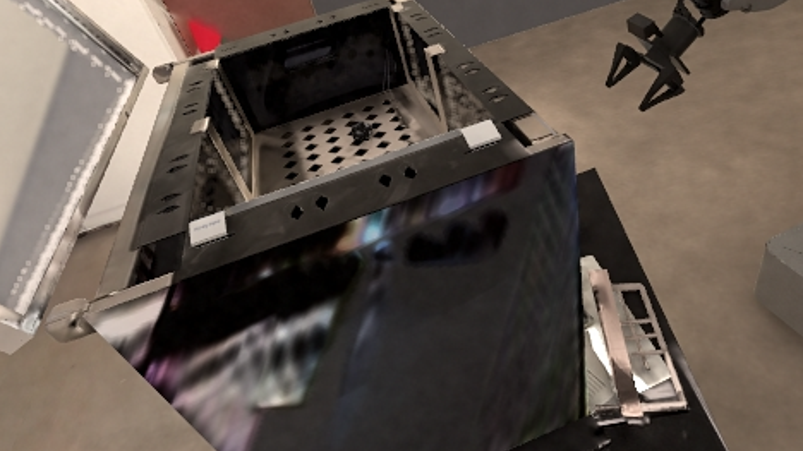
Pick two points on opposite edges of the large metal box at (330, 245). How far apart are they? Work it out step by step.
Physical span: about 56.0 cm
Opposite edges: (159, 109), (559, 428)
Span in the image = sqrt((559 - 159)^2 + (428 - 109)^2) = 512 px
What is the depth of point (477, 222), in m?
0.388
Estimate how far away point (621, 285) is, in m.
0.730
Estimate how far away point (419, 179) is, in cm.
36.9
